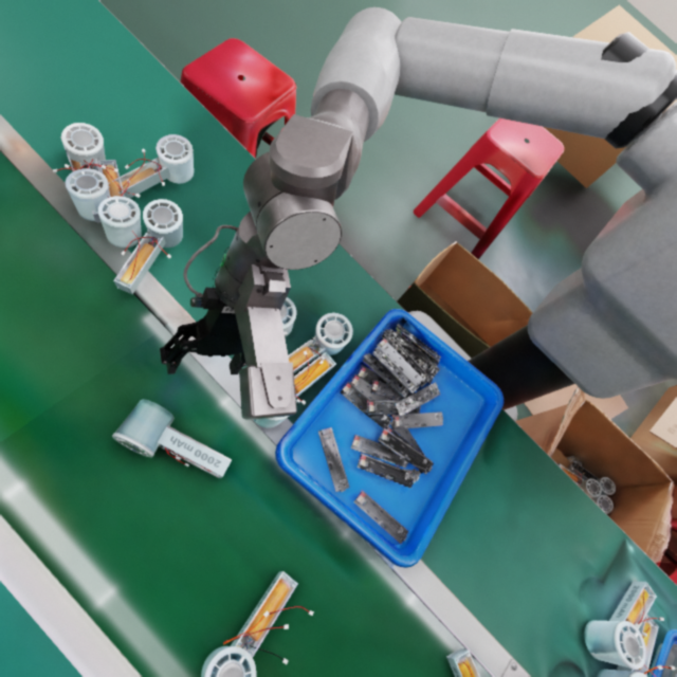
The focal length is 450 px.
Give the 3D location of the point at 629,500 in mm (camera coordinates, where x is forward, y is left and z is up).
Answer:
(1437, -934, -520)

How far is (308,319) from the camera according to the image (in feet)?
2.519

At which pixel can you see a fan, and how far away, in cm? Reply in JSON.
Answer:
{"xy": [276, 598], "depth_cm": 58.0}

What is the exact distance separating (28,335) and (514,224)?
2005 mm

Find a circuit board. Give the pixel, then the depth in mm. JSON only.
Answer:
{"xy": [334, 462], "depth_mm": 670}

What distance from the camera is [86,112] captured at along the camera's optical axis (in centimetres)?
79.6

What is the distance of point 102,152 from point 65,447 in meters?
0.465

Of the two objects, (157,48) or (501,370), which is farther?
(157,48)

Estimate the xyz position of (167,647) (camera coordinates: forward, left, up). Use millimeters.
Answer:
(552, 210, -381)

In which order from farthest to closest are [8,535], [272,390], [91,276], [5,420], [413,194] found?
[413,194] → [91,276] → [5,420] → [8,535] → [272,390]

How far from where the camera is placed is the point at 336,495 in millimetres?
655

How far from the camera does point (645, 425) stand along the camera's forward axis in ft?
5.990

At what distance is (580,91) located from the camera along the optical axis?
18.77 inches

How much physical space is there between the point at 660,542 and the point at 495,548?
2.892 feet

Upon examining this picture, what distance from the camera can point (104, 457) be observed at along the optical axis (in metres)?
0.609

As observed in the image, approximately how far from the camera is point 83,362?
64.6cm

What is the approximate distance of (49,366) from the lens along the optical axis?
631 millimetres

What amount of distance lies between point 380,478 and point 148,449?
1.095 ft

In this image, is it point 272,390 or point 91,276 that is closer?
point 272,390
